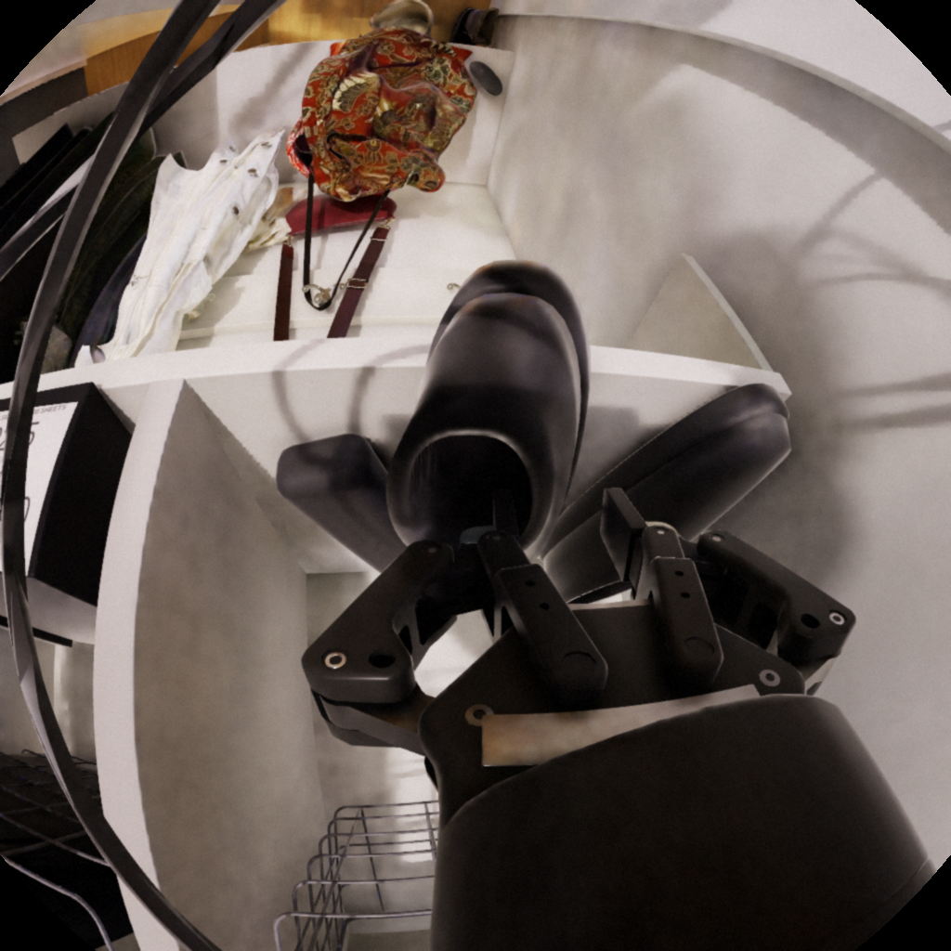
Lining my fingers up with the surface at column 623, row 587 takes a sideways move of 94mm to the right.
The straight-line distance between the gripper tips and the surface at column 795, row 225 is 256mm.
From the current fingertip position, the surface at column 468, row 520 is reached by moving 37mm to the left, 17mm down and 23mm forward.
For the fingertips to be even with the surface at column 623, row 587, the arm must advance 133mm.
